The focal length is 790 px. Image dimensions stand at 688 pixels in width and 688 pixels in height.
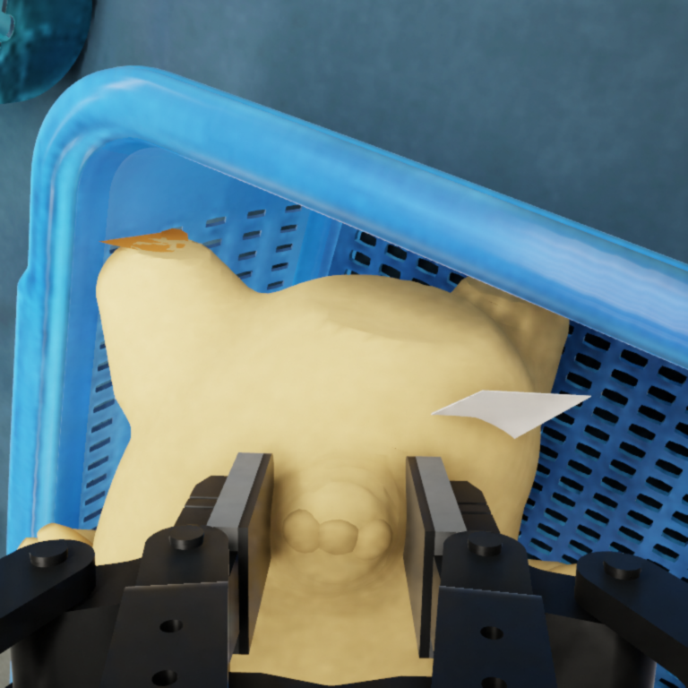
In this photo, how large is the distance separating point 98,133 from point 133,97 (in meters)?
0.016

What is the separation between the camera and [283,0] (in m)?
0.261

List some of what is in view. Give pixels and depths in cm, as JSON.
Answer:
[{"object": "blue basket", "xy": [145, 170], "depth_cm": 20.0}]

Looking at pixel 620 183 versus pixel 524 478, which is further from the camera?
pixel 620 183

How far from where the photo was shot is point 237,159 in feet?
0.528

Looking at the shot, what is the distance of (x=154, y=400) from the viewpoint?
7.47 inches

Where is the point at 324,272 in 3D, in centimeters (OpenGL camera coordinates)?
(-0.7, 2.6, -28.3)

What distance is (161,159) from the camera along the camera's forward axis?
0.200m

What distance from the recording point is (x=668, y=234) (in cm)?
23.1

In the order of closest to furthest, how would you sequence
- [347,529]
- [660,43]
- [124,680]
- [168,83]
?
[124,680] < [347,529] < [168,83] < [660,43]

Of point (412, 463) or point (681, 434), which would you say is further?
point (681, 434)

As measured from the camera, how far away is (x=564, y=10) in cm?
22.3

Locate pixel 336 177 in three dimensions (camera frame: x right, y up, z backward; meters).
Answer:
(-0.001, 0.032, -0.152)

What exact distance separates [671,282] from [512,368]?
0.147 feet

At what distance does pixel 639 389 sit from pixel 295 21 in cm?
16.3

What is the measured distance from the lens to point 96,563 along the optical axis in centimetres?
20.0

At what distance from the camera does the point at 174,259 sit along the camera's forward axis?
195mm

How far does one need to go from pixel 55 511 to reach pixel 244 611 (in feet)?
0.445
